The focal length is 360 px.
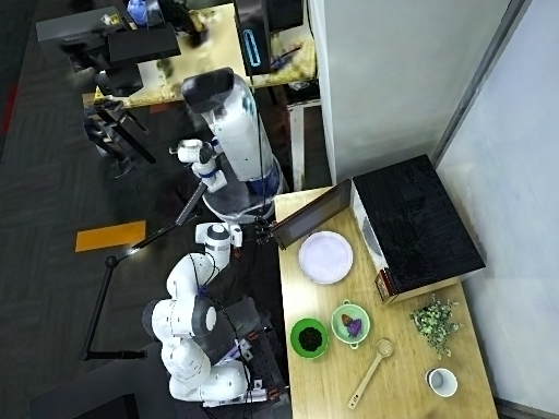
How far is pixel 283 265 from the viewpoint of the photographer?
5.509 ft

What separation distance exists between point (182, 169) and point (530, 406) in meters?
2.617

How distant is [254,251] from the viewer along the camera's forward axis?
102.53 inches

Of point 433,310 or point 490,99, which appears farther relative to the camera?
point 433,310

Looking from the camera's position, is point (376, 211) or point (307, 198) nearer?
point (376, 211)

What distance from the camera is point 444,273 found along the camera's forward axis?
126.2cm

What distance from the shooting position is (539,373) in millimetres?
1113

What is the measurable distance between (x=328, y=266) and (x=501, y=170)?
0.789m

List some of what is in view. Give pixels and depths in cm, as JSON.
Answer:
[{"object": "light green bowl", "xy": [336, 319], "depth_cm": 153.9}, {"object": "green plant", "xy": [436, 322], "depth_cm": 129.0}, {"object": "black microwave", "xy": [421, 222], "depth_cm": 134.1}, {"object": "bright green bowl", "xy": [302, 323], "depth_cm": 153.1}, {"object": "light purple plate", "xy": [331, 252], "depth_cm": 165.4}, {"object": "beige spoon", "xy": [381, 346], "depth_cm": 147.0}]

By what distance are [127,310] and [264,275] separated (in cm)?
105.1

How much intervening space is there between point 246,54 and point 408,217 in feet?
2.680

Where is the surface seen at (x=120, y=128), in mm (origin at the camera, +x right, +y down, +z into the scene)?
(-1150, -589, 2606)

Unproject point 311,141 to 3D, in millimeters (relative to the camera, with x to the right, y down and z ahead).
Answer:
(255, -540, 2848)

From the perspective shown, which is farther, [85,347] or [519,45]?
[85,347]

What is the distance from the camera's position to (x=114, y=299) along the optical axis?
2.680 metres

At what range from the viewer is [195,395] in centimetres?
119.5

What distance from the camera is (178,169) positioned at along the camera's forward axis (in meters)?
2.995

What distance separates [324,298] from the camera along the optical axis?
1.589 meters
